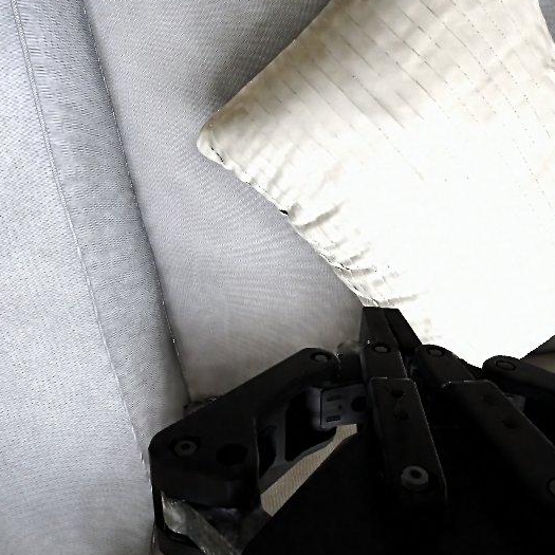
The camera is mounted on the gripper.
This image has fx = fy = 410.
Can you tell how far pixel (197, 359) is from the camera?
a. 1.131 m b. 0.541 m
b.
Which would the camera see as farther away: pixel (327, 504) or pixel (464, 326)?
a. pixel (327, 504) b. pixel (464, 326)
b.
I want to know how far pixel (465, 354) is from the camera.
a. 0.207 m b. 0.403 m c. 0.054 m d. 0.106 m
b.
what is distance of pixel (519, 537) to the camera
a. 0.203 m b. 0.117 m c. 0.352 m d. 0.067 m
d.
Would you say pixel (475, 105) or pixel (432, 251) is farther from the camera?
a. pixel (432, 251) b. pixel (475, 105)
a.
If you measured straight from pixel (464, 326) to pixel (197, 359) with a ruler, what would you get?
a. 0.197 m b. 0.119 m c. 0.327 m
c.
